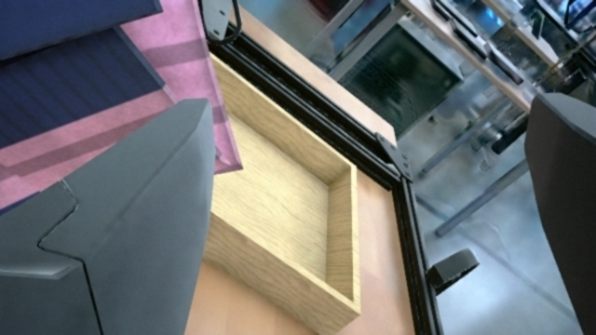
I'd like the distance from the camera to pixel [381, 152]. Seen from the camera, pixel [381, 152] lies at a depth of 87.1 cm.
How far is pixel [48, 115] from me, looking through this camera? In camera coordinates, pixel [48, 115] has a depth of 23.6 cm.
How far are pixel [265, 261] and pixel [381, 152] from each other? A straight line from pixel [265, 261] to pixel [381, 152] would be 39.8 cm long.
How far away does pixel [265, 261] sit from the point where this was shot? Pixel [265, 261] has a depth from the camera of 50.5 cm.
